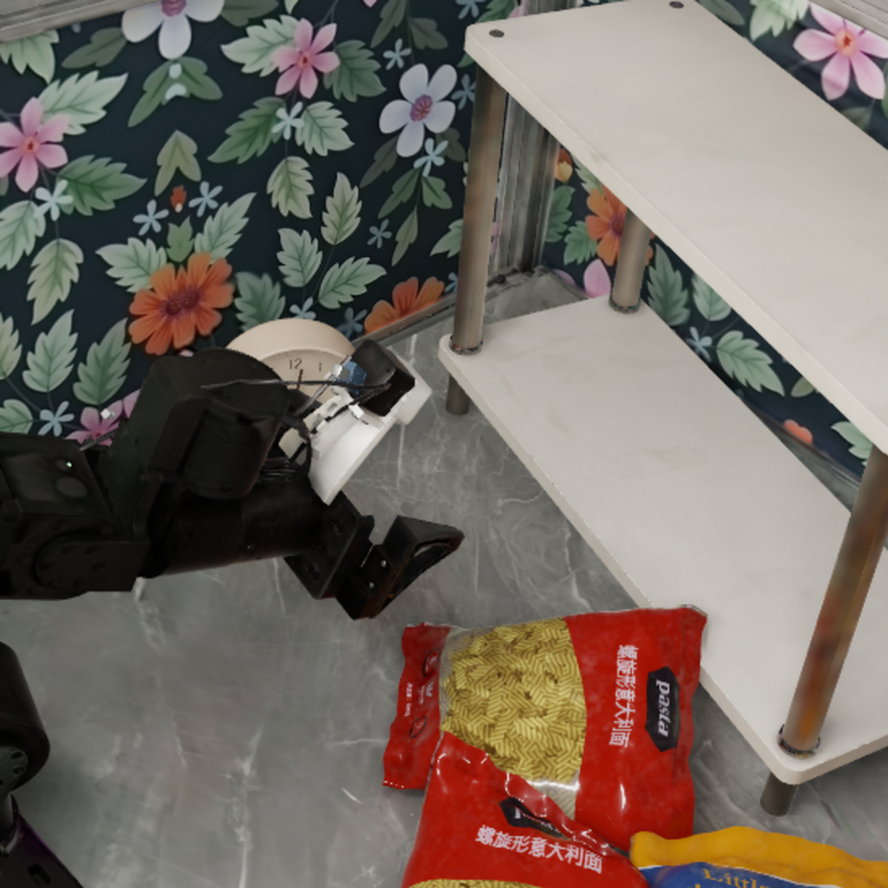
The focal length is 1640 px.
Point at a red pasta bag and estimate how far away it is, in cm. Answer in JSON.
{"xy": [585, 715], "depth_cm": 109.4}
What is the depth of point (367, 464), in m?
1.34
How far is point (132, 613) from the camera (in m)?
1.19
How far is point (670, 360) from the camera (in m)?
1.39
